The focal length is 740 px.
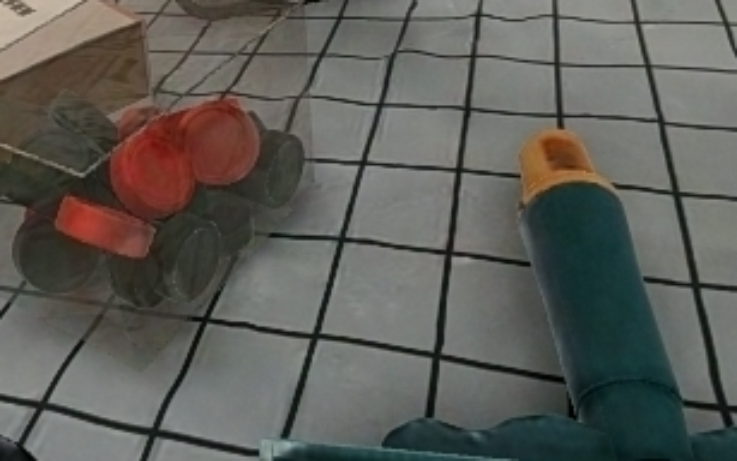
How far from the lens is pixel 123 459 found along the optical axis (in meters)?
0.204

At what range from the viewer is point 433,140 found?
0.324 metres

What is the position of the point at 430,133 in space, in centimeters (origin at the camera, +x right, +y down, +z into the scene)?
(2.2, -4.2, 32.8)

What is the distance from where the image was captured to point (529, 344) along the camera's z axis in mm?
245

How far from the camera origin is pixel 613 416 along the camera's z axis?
7.60 inches

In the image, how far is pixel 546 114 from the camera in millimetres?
341

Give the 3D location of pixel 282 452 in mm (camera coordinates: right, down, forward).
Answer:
(-20, 47, 158)

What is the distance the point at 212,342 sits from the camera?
9.42 inches

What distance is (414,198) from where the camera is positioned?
0.970ft

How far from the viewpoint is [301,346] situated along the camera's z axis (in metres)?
0.239
